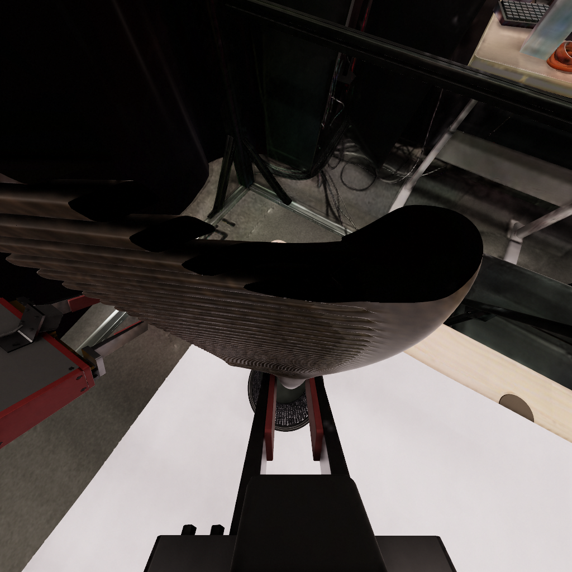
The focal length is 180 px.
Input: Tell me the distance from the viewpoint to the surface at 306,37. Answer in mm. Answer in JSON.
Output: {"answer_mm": 574}
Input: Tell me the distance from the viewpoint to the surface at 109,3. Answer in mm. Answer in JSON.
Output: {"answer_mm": 538}
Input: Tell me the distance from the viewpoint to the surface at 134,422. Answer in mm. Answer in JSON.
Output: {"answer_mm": 276}
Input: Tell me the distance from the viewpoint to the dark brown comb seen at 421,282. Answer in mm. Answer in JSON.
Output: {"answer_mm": 23}
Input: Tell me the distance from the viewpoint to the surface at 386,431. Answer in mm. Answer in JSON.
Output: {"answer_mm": 283}
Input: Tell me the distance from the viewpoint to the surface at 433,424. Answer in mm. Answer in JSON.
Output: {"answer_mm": 288}
